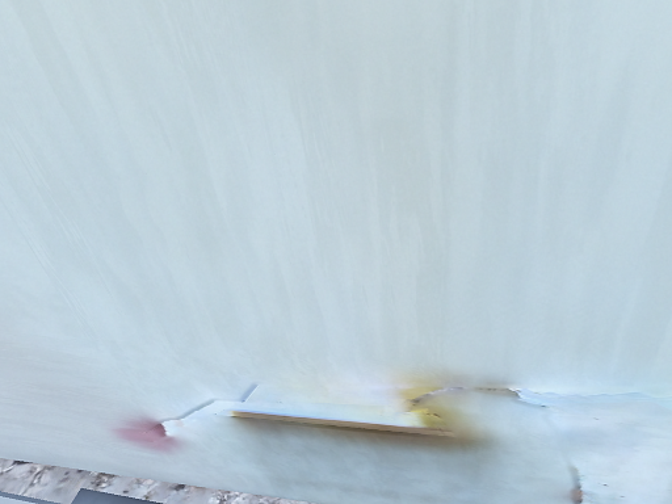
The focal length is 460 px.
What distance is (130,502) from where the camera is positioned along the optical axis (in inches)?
106.57

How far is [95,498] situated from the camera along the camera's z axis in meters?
2.750
